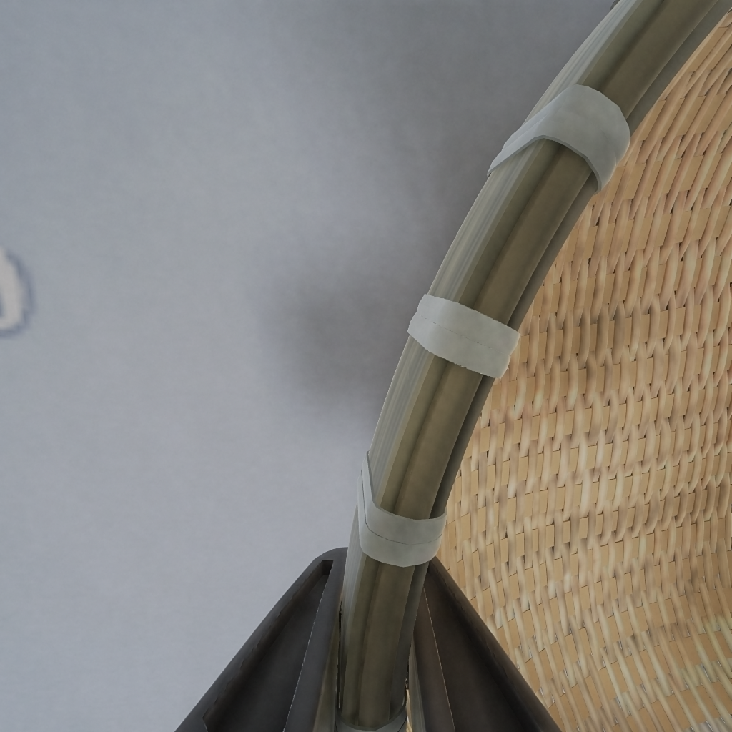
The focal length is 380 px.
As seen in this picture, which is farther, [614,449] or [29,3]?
[614,449]

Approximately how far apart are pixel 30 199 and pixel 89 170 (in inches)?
0.68

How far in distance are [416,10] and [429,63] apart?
0.041ft

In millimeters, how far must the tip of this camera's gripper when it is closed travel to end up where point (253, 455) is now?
65

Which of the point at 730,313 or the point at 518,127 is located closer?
the point at 518,127

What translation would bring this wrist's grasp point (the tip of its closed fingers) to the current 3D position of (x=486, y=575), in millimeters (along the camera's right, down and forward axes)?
(45, 34, 61)

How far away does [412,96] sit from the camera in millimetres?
110

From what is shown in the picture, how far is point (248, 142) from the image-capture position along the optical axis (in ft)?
0.35

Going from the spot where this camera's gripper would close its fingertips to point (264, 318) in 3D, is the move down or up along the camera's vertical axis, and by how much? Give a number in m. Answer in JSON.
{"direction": "up", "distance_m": 0.064}

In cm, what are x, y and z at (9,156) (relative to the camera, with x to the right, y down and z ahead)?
(-9.2, -5.4, 9.7)

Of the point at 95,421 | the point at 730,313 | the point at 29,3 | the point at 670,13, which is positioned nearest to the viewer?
the point at 670,13

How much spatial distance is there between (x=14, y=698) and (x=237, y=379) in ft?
0.52

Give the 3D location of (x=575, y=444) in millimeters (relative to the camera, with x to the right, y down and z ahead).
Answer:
(82, 31, 148)

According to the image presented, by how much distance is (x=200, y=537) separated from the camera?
141 mm

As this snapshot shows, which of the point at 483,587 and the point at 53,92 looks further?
the point at 483,587

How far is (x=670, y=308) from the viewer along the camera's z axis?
0.449 feet

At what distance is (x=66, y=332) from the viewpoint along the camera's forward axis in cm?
11.2

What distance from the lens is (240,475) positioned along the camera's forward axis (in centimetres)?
13.6

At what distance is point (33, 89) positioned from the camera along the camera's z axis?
9.4 centimetres

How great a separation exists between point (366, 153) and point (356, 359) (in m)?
0.06

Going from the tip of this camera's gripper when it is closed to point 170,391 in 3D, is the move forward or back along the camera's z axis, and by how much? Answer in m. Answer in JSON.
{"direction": "forward", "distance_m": 0.035}

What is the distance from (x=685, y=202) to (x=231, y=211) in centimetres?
14.4

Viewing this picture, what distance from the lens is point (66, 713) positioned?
6.04 inches

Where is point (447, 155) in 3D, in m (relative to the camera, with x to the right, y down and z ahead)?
(0.025, -0.065, 0.117)

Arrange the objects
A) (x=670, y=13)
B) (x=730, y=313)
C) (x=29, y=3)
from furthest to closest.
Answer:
(x=730, y=313) > (x=29, y=3) > (x=670, y=13)

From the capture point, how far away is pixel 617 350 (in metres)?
0.14

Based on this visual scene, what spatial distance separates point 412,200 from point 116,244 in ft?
0.29
